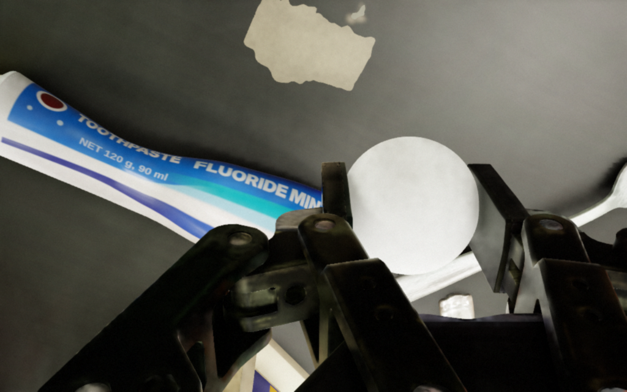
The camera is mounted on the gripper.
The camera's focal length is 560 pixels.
Operator: camera distance: pixel x=230, y=239 less than pixel x=52, y=71? Yes or no?
Robot: Yes.
Operator: the depth at pixel x=458, y=179 (mm)?
Robot: About 149 millimetres.
Operator: depth of pixel x=16, y=218
Report lengths in mm.
Robot: About 261 millimetres.
Operator: Could you check which is nearer to the camera, pixel x=604, y=302 or pixel x=518, y=188?
Robot: Pixel x=604, y=302.
Operator: How far is pixel x=518, y=188 away from pixel x=230, y=239 (mm)?
Robot: About 178 millimetres.
Operator: Given 200 millimetres, is pixel x=167, y=341 nearer the camera than that? Yes or no?
Robot: Yes.
